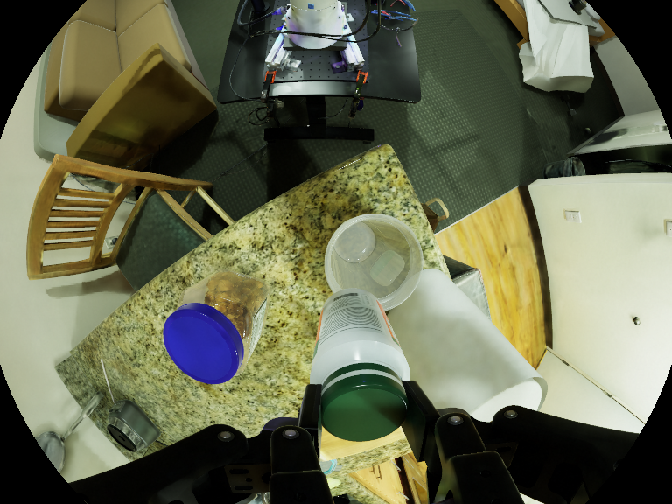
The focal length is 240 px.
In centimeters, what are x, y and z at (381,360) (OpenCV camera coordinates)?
(2.0, 4.8, 10.0)

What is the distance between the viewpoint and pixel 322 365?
104 millimetres

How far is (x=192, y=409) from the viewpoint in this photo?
0.48 metres

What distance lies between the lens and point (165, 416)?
483mm

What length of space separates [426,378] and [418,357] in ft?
0.12

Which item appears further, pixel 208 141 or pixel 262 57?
pixel 208 141

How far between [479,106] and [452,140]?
1.279ft

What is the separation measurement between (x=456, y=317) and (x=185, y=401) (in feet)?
2.16

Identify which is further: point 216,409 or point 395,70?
point 395,70

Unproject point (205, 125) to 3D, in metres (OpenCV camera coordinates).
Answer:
(-0.823, -0.796, 1.241)

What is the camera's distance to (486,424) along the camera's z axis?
0.06m

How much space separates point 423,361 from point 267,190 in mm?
1277

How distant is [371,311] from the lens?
14.2 cm

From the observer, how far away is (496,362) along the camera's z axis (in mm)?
193

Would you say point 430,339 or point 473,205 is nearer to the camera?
point 430,339

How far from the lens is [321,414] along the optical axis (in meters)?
0.08

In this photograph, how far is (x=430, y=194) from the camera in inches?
53.84

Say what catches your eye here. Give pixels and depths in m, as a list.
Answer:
- grey long handled utensil (101, 396): 0.453 m
- clear tall cup (354, 255): 0.419 m
- wooden chair (159, 236): 0.717 m
- small bottle (346, 325): 0.122 m
